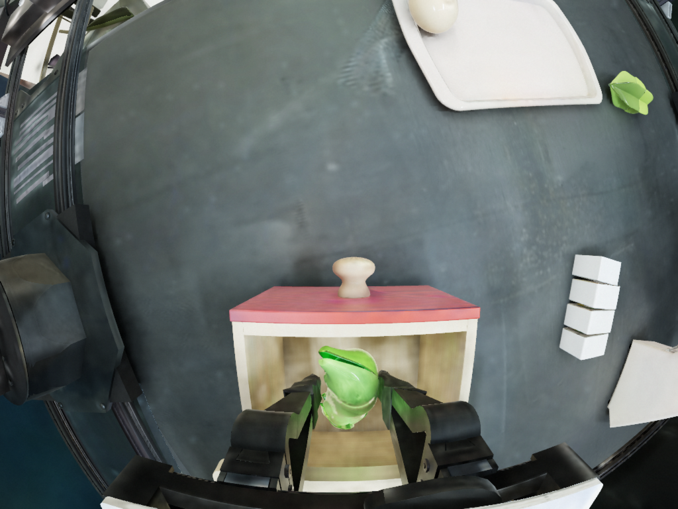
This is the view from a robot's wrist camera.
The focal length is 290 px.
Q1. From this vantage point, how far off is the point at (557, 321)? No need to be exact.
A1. Around 22 centimetres

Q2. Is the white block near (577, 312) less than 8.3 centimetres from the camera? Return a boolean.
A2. False

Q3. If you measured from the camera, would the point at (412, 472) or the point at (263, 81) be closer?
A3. The point at (412, 472)

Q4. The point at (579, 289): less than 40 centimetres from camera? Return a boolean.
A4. True

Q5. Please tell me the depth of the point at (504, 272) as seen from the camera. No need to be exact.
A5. Around 22 centimetres

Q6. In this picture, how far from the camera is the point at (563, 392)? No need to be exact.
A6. Around 23 centimetres

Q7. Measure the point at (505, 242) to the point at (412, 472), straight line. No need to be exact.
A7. Around 19 centimetres

